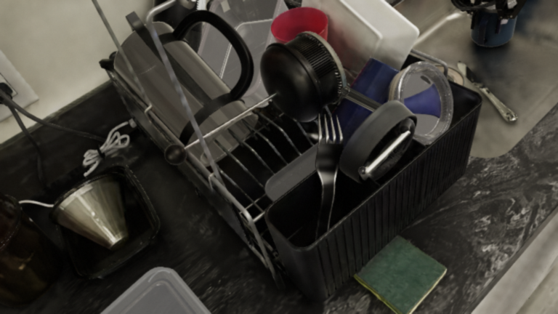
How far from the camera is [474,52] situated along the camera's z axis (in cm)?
94.5

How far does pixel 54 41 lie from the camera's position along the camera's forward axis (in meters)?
0.621

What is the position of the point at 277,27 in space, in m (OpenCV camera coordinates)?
(-0.003, -0.180, 0.575)

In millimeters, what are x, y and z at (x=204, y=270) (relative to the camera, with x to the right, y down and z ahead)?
(-97, 148, 537)

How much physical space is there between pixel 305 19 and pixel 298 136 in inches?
6.87

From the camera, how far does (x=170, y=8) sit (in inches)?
23.20

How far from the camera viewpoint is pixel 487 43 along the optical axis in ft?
3.049

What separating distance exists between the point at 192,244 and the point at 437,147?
34.6 cm

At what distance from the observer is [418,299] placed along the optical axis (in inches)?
17.41

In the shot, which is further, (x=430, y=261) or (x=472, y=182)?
(x=472, y=182)

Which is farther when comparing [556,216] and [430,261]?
[556,216]

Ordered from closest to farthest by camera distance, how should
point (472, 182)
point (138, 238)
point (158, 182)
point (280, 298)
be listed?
point (280, 298) → point (472, 182) → point (138, 238) → point (158, 182)

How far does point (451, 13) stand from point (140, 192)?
87.8cm

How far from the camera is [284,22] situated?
0.583m

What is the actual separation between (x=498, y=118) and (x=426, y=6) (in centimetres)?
34.2

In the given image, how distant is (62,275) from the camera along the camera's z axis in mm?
577

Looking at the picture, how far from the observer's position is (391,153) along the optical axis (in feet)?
1.353
